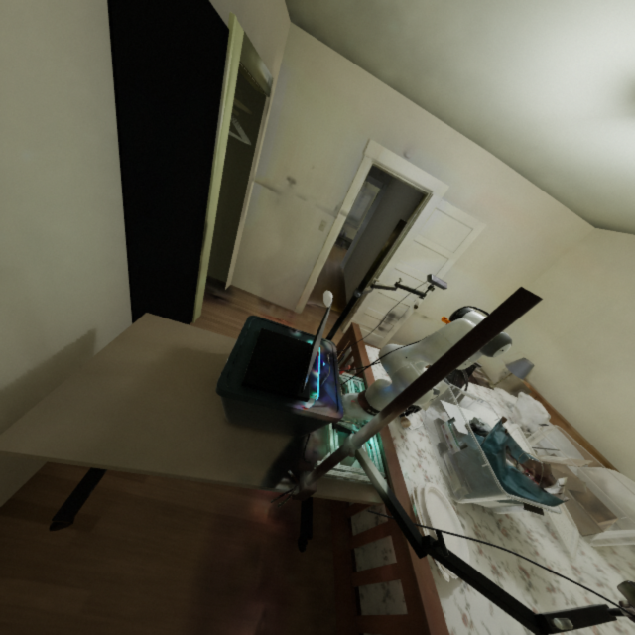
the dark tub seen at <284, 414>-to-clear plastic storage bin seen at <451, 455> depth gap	35 cm
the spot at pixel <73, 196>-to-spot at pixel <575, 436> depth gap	112 cm
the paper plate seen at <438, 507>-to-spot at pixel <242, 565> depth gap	20 cm
